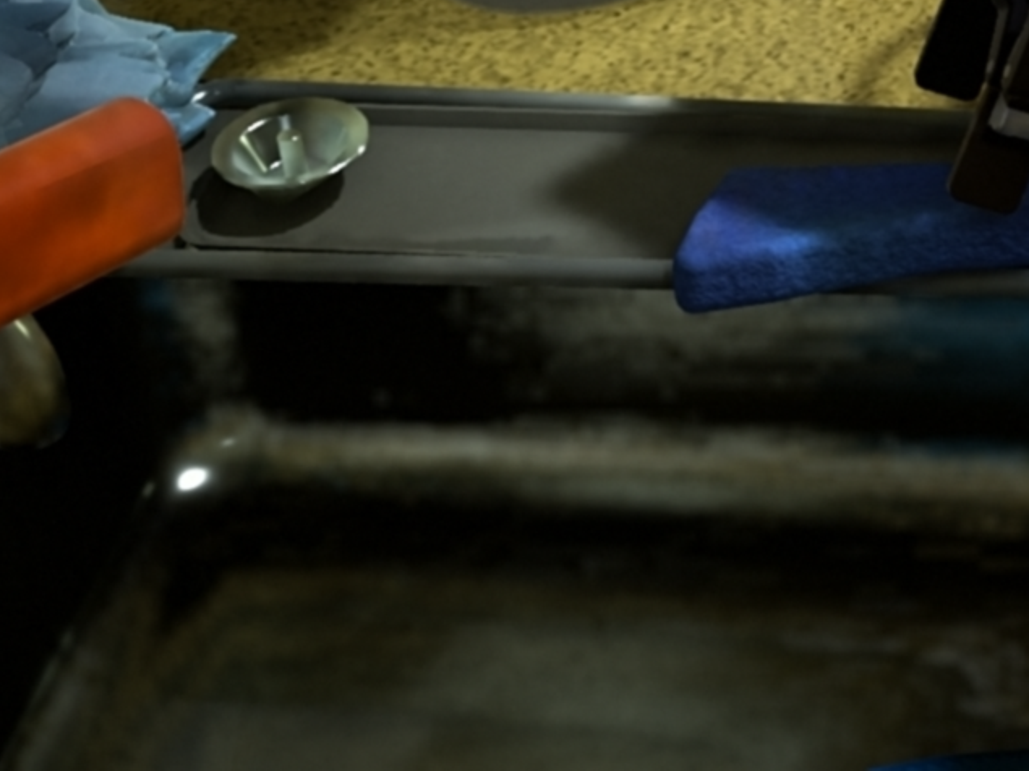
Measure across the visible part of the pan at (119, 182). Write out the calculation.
Actual span ~ 2.9 cm
Opposite edges: (21, 141), (93, 280)
Span in the image = sqrt((93 - 21)**2 + (280 - 141)**2) = 157 px
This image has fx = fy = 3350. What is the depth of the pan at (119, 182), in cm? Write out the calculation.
Distance = focal length * actual span / span in the image = 3350 * 2.9 / 157 = 61.9 cm
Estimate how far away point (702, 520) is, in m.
1.203
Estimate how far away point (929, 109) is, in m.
1.111
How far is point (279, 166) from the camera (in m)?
1.139
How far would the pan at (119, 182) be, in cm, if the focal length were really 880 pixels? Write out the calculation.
Distance = focal length * actual span / span in the image = 880 * 2.9 / 157 = 16.3 cm
